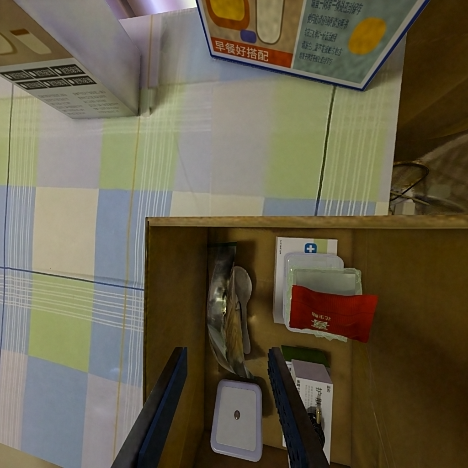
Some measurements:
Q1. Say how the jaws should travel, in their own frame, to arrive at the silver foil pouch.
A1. Left 0.5in; up 0.1in; forward 2.2in

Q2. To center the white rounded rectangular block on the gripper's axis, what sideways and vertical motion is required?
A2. Right 0.7in; down 5.5in

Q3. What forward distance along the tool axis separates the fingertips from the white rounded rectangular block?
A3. ~3.3in

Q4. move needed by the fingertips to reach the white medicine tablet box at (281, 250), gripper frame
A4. Right 2.6in; up 2.7in; forward 3.4in

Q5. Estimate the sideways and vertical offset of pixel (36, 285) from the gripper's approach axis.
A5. Left 15.6in; down 0.7in

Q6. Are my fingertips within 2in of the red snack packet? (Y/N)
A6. N

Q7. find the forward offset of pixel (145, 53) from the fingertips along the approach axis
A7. ~5.9in

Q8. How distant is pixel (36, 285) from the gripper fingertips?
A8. ~17.4in

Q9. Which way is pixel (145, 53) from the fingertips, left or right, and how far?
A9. Left 5.6in

